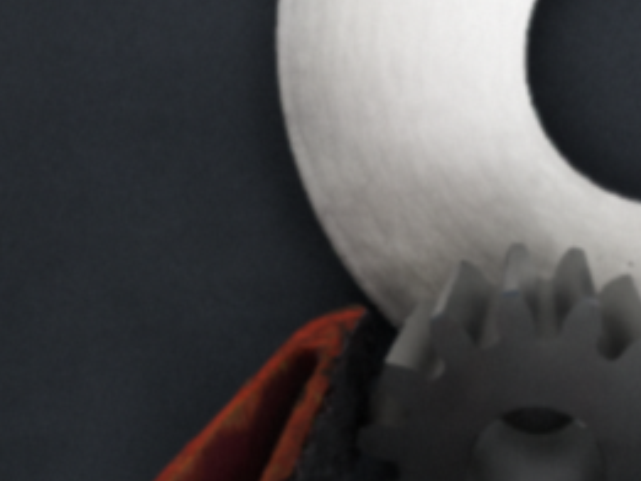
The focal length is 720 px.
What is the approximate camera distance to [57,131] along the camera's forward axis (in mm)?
152

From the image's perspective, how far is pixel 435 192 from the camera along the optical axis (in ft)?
0.41

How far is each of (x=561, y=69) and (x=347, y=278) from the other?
56 mm

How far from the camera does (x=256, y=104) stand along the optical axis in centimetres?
13.9

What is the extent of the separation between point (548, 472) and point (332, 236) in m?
0.06

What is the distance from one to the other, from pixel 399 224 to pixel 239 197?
34 millimetres

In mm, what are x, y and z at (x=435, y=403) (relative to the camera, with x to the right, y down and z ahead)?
(13, 18, 82)

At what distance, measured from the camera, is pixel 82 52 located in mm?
147

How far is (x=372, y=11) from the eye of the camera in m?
0.12

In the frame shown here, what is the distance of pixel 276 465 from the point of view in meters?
0.07

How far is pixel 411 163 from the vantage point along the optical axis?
4.92 inches

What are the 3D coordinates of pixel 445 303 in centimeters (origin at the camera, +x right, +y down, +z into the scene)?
(1.5, 0.7, 8.3)

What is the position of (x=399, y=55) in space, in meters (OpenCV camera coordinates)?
(0.014, -0.032, 0.121)

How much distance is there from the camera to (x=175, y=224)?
15.0cm

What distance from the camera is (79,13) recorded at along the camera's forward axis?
0.15 meters
